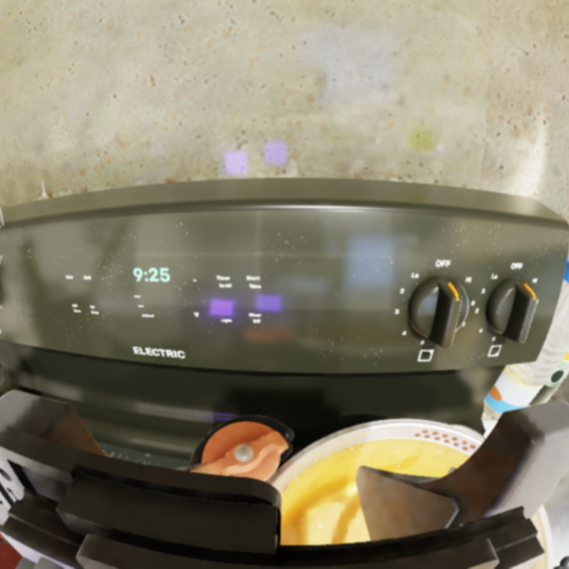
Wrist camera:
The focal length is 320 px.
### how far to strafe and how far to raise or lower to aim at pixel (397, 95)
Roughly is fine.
Right: 0.11 meters / up: 0.23 meters.

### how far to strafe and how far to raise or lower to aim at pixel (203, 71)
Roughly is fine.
Left: 0.08 meters / up: 0.25 meters.

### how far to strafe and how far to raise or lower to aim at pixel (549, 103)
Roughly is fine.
Right: 0.29 meters / up: 0.26 meters.

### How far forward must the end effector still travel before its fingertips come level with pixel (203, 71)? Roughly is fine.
0.19 meters.

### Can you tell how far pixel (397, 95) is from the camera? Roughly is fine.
0.25 meters.

